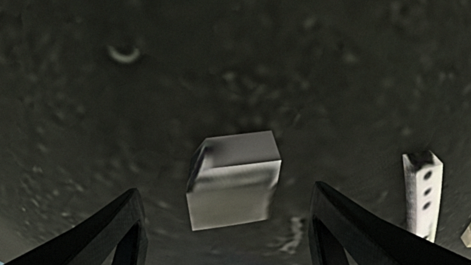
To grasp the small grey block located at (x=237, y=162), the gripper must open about 32 mm.
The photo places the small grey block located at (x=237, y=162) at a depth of 91 mm.
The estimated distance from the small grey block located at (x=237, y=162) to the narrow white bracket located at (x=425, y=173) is 92 mm.
